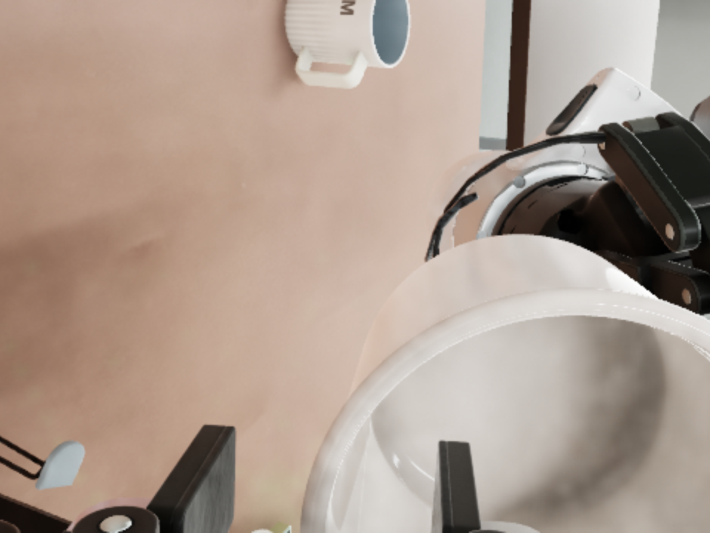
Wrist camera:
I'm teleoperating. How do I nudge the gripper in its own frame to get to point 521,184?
right 6.5 centimeters, up 4.1 centimeters and forward 21.3 centimeters
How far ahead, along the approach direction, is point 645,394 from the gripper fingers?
roughly 5.5 centimeters
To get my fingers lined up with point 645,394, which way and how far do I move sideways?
right 8.1 centimeters
